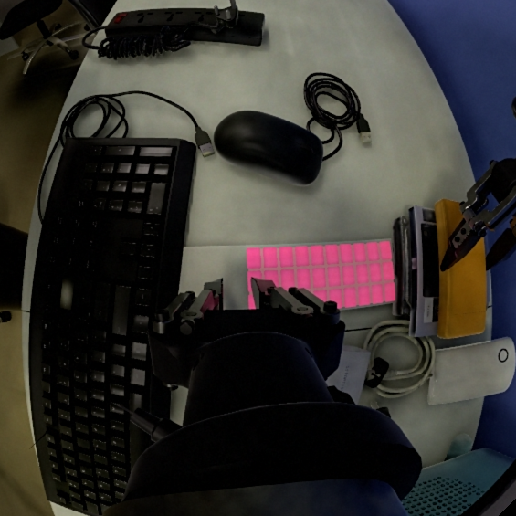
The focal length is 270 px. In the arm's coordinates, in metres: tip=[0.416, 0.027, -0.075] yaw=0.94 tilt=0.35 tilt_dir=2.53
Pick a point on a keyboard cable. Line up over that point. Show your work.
Keyboard cable: at (203, 142)
Where the gripper would land: (236, 281)
Error right in the image ≈ -0.029 m
Error up in the image ≈ 0.140 m
Image right, in the arm's axes = (cos(yaw), sin(yaw)) = (cos(0.94), sin(0.94)) = (0.590, 0.808)
Image up, in the arm's axes = (-sin(yaw), cos(yaw)) = (-0.808, 0.590)
Move = error right × image right + error up × image up = -0.029 × (0.590, 0.808) + 0.140 × (-0.808, 0.590) = (-0.130, 0.059) m
Goal = tip + move = (0.416, 0.027) + (-0.130, 0.059) = (0.286, 0.086) m
Distance to move = √((-0.130)² + 0.059²) = 0.143 m
Already lined up (within 0.02 m)? 0.143 ≥ 0.02, so no
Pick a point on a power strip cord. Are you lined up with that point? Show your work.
Power strip cord: at (156, 42)
Where the gripper would land: (236, 281)
Error right in the image ≈ -0.092 m
Error up in the image ≈ 0.296 m
Image right, in the arm's axes = (cos(yaw), sin(yaw)) = (cos(0.94), sin(0.94)) = (0.590, 0.808)
Image up, in the arm's axes = (-sin(yaw), cos(yaw)) = (-0.808, 0.590)
Move = error right × image right + error up × image up = -0.092 × (0.590, 0.808) + 0.296 × (-0.808, 0.590) = (-0.293, 0.100) m
Goal = tip + move = (0.416, 0.027) + (-0.293, 0.100) = (0.123, 0.127) m
Distance to move = √((-0.293)² + 0.100²) = 0.310 m
Lined up (within 0.02 m)? 0.310 ≥ 0.02, so no
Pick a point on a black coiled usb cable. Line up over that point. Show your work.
Black coiled usb cable: at (308, 93)
Where the gripper would land: (236, 281)
Error right in the image ≈ 0.093 m
Error up in the image ≈ 0.209 m
Image right, in the arm's axes = (cos(yaw), sin(yaw)) = (cos(0.94), sin(0.94)) = (0.590, 0.808)
Image up, in the arm's axes = (-sin(yaw), cos(yaw)) = (-0.808, 0.590)
Move = error right × image right + error up × image up = 0.093 × (0.590, 0.808) + 0.209 × (-0.808, 0.590) = (-0.114, 0.198) m
Goal = tip + move = (0.416, 0.027) + (-0.114, 0.198) = (0.302, 0.225) m
Distance to move = √((-0.114)² + 0.198²) = 0.228 m
Already lined up (within 0.02 m)? 0.228 ≥ 0.02, so no
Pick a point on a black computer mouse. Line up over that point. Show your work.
Black computer mouse: at (274, 142)
Where the gripper would land: (236, 281)
Error right in the image ≈ 0.038 m
Error up in the image ≈ 0.121 m
Image right, in the arm's axes = (cos(yaw), sin(yaw)) = (cos(0.94), sin(0.94)) = (0.590, 0.808)
Image up, in the arm's axes = (-sin(yaw), cos(yaw)) = (-0.808, 0.590)
Move = error right × image right + error up × image up = 0.038 × (0.590, 0.808) + 0.121 × (-0.808, 0.590) = (-0.075, 0.102) m
Goal = tip + move = (0.416, 0.027) + (-0.075, 0.102) = (0.341, 0.129) m
Distance to move = √((-0.075)² + 0.102²) = 0.127 m
Already lined up (within 0.02 m)? 0.127 ≥ 0.02, so no
